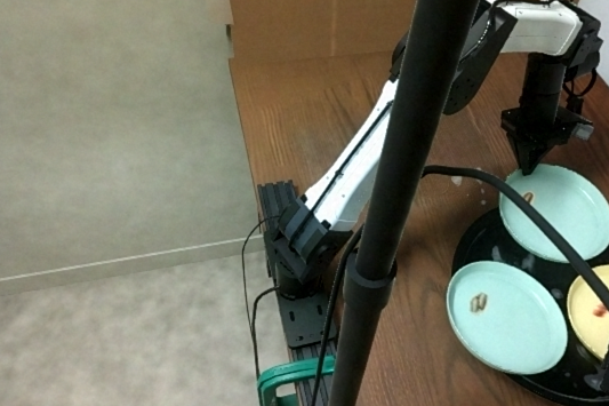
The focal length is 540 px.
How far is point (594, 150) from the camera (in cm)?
107.7
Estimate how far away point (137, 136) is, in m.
1.255
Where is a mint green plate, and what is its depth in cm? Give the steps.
Pixel: (528, 331)
Opposite edges: (458, 271), (552, 365)
Size in pixels = √((552 - 458)² + (365 - 271)²) = 133 px
True size ≈ 18.5 cm
Depth = focal length · true size / size in pixels = 540 · 18.5 / 133 = 75.1 cm
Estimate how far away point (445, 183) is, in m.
0.987
